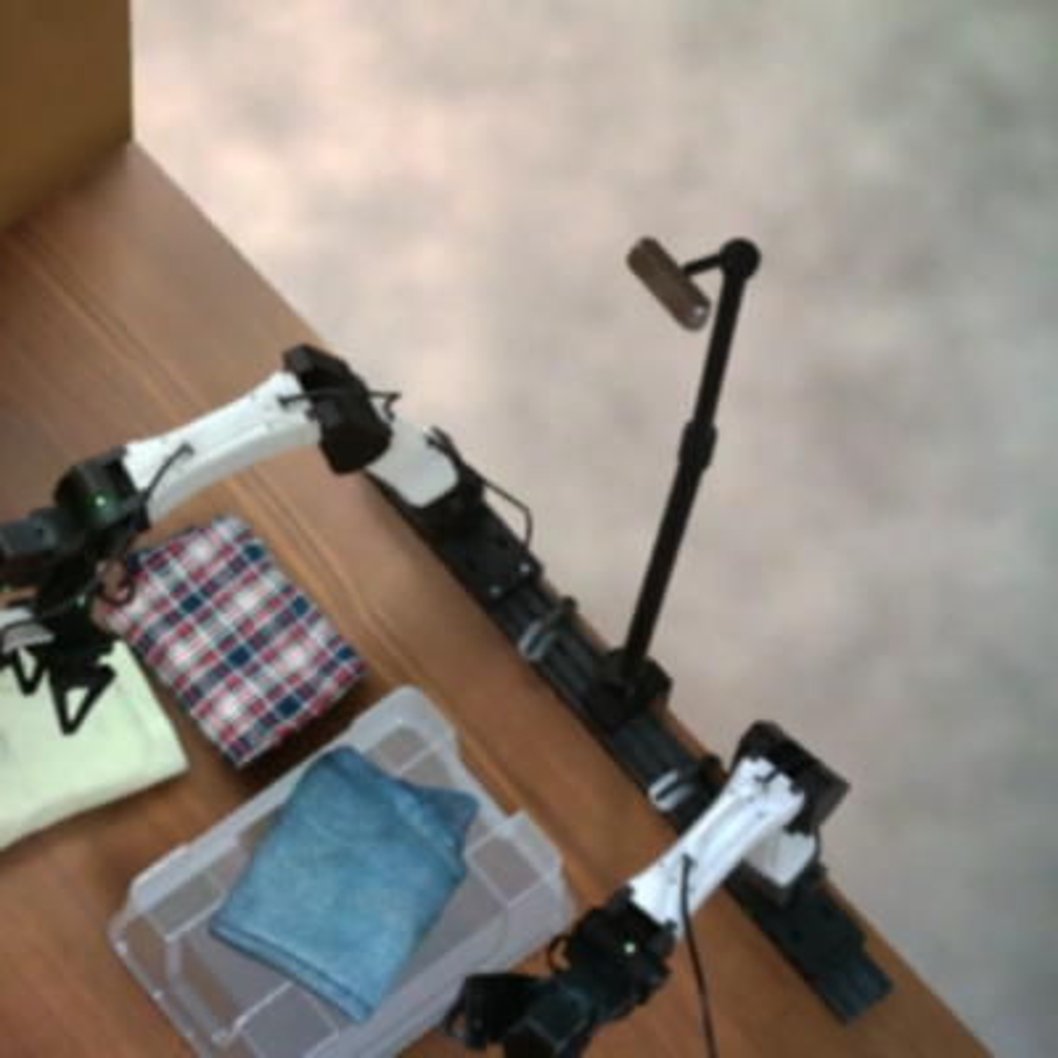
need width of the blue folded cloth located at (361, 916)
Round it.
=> around 18 cm
